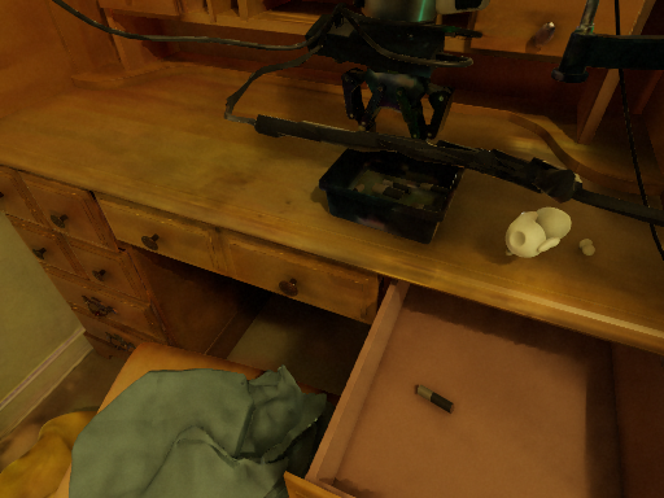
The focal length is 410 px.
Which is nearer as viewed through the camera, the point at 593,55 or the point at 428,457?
the point at 593,55

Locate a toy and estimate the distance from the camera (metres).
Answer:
[544, 226], 0.459 metres

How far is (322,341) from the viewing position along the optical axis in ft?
4.433

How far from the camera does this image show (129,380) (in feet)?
2.513

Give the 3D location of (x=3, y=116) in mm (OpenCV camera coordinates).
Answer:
(-681, -275, 843)

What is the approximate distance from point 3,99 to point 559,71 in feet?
3.304

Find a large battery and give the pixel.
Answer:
(444,403)

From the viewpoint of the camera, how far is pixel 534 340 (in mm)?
615

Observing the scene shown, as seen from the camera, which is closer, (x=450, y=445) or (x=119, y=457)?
(x=450, y=445)

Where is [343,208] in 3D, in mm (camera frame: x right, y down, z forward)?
(15, -56, 557)

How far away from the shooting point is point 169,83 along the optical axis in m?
0.964

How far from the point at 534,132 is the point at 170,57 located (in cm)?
88.3

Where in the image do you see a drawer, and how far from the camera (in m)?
(88, 296), 1.018 m

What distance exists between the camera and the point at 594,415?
529mm

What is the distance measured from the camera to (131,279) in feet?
2.867

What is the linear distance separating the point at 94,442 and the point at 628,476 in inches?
27.86

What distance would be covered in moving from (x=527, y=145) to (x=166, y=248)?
659 mm

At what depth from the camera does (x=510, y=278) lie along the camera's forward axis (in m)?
0.486

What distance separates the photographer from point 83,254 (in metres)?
0.881
